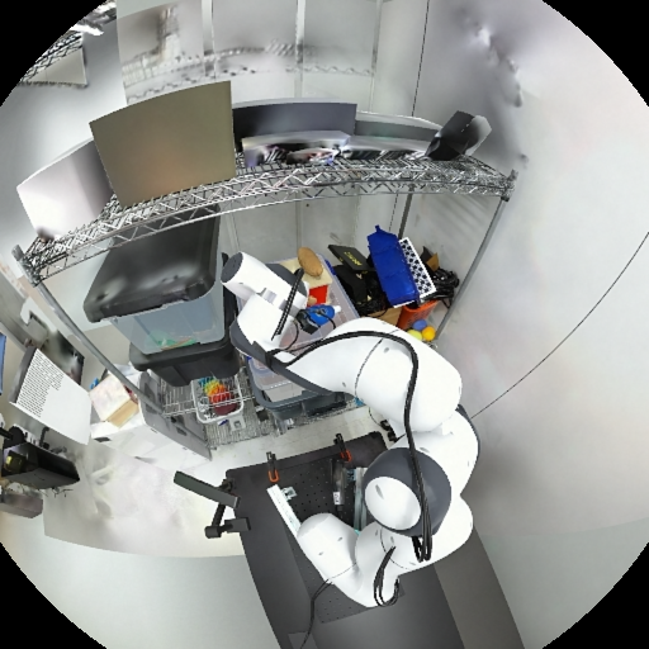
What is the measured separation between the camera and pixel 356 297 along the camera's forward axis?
1.092m

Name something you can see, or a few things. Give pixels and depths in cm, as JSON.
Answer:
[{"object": "flat black box", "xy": [351, 257], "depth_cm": 122.0}, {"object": "clear bin", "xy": [146, 334], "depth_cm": 72.3}, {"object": "blue tray", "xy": [385, 266], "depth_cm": 106.6}, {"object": "tan bin", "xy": [138, 167], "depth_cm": 33.7}]

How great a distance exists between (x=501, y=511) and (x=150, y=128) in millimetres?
1941

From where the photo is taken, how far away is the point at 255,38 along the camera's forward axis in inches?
29.48

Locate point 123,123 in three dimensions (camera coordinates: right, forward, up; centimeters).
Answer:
(-32.5, 26.0, 32.5)

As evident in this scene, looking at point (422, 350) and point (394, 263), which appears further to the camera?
point (394, 263)

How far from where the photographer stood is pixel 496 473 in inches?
40.47

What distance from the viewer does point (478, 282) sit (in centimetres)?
98.4

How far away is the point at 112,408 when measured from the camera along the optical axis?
2.463 feet

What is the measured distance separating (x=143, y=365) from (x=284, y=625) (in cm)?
104.1

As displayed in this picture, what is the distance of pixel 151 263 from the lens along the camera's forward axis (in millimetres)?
674

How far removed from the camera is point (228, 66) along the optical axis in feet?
2.734

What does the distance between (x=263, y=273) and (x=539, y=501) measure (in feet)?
4.627

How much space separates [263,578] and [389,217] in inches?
71.92

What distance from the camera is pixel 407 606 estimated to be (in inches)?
20.47

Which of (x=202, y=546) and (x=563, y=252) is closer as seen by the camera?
(x=563, y=252)

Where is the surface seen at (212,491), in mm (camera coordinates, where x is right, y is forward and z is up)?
(-262, 508, -390)

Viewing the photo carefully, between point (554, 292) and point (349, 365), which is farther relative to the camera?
point (554, 292)
